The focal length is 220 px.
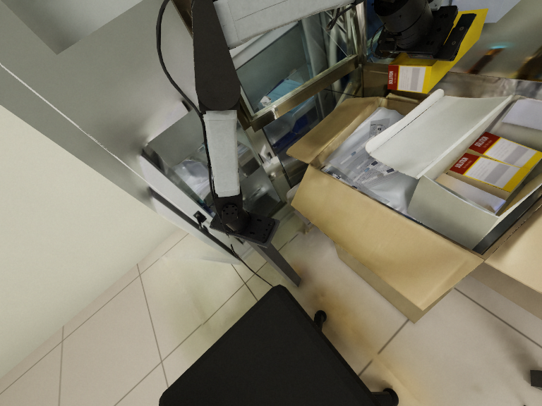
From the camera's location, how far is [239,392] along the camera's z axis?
50.4 cm

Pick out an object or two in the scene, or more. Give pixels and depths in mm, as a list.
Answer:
- brown cardboard carton (420, 259): 361 mm
- solution box (516, 156): 380 mm

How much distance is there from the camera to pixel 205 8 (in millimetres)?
242

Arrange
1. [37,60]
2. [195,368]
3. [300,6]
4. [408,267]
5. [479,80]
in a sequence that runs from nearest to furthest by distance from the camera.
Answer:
[300,6]
[408,267]
[479,80]
[37,60]
[195,368]

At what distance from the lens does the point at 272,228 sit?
0.561m

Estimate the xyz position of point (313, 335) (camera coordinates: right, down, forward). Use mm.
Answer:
(103, 319, 519)

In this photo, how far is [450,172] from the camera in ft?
1.351

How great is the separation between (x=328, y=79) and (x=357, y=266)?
2.301 ft

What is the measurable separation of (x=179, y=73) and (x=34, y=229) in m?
1.158

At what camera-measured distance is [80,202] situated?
114.2cm

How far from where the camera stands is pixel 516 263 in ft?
0.950

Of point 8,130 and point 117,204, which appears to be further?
point 117,204

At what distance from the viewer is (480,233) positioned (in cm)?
32.5

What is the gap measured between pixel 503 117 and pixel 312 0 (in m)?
0.398

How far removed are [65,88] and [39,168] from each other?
754 millimetres

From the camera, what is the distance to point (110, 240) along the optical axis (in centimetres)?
134.0

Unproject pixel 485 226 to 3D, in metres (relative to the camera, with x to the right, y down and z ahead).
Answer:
(0.300, 0.033, 0.301)

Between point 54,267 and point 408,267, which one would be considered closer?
point 408,267
